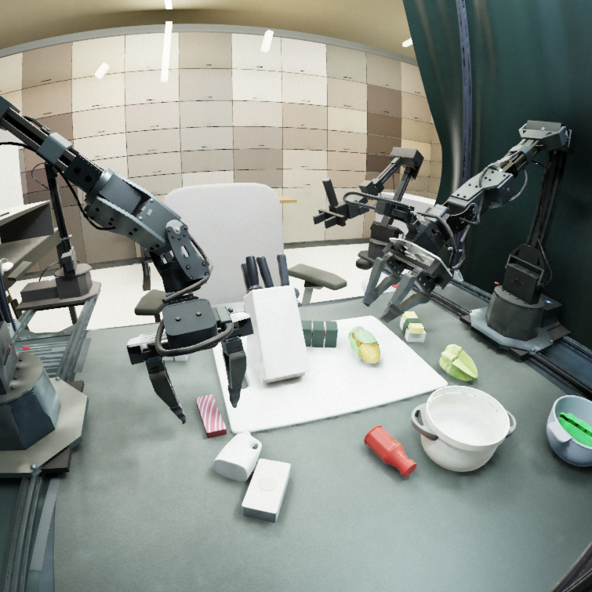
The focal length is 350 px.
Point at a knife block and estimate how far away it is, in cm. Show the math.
Pixel: (274, 332)
Edge pixels: (264, 288), (282, 379)
Apparent span = √((282 - 264)² + (379 - 288)²) = 93 px
Actual span ≈ 13.7 cm
Distance = focal length · actual span / apparent span = 350 · 13.7 / 93 = 51.6 cm
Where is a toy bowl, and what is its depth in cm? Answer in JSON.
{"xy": [587, 458], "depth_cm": 26.1}
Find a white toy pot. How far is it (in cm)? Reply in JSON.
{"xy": [481, 420], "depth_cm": 38.6}
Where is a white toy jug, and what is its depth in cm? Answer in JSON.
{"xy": [237, 463], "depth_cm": 34.7}
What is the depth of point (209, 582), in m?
0.24
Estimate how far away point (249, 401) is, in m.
0.48
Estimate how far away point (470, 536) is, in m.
0.25
